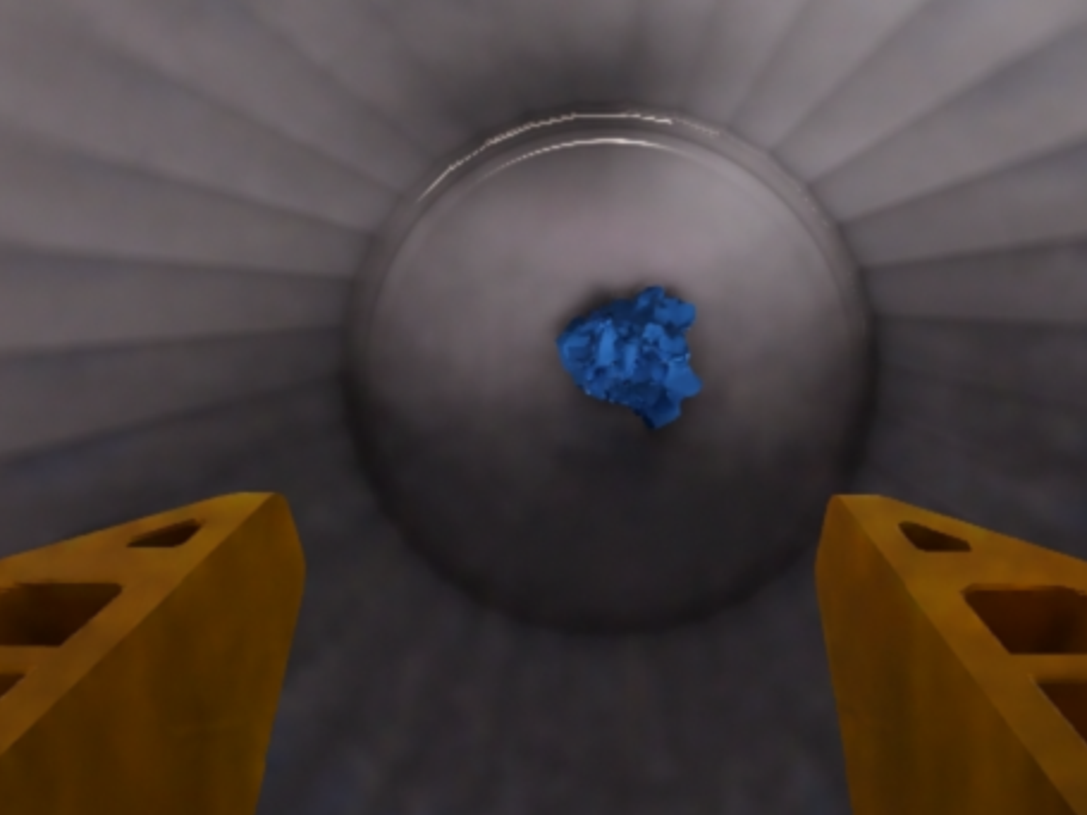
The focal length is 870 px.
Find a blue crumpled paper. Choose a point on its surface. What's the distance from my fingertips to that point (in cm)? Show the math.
Where the fingertips would meet: at (552, 527), depth ~ 9.7 cm
Blue crumpled paper: at (615, 347), depth ~ 28.3 cm
Forward = object depth - fingertip depth = 28.3 - 9.7 = 18.6 cm
Right of the fingertips ~ 0.9 cm
Down from the fingertips ~ -3.4 cm
Total distance = sqrt(forward**2 + right**2 + down**2) = sqrt(18.6**2 + 0.9**2 + (-3.4)**2) = 18.9 cm
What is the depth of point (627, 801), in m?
0.230
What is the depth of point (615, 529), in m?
0.324
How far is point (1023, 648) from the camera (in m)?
0.078
